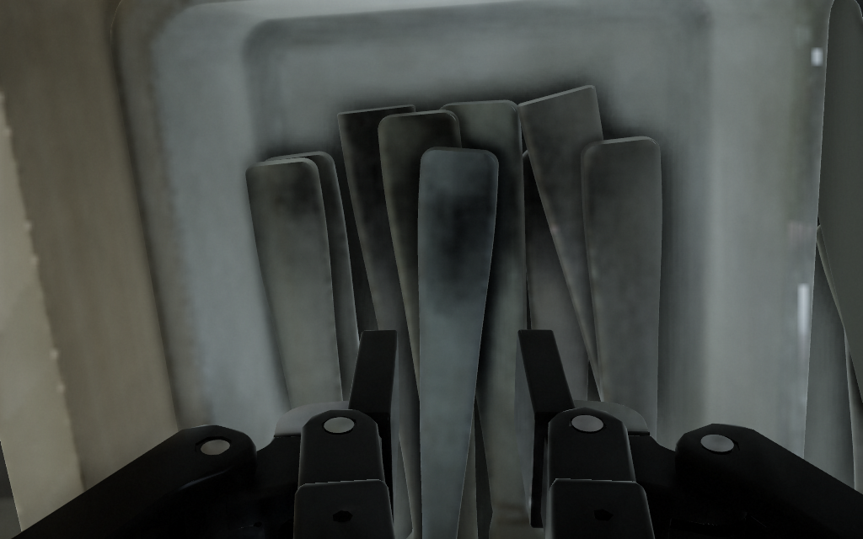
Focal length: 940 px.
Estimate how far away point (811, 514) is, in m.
0.119
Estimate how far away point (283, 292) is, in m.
0.222
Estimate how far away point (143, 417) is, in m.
0.177
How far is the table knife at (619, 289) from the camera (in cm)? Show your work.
Real size: about 1.6 cm
Edges: (590, 290), (659, 288)
Apparent size = sqrt((659 - 590)^2 + (290 - 288)^2) = 69 px
Depth = focal length * real size / apparent size = 940 * 1.6 / 69 = 21.8 cm
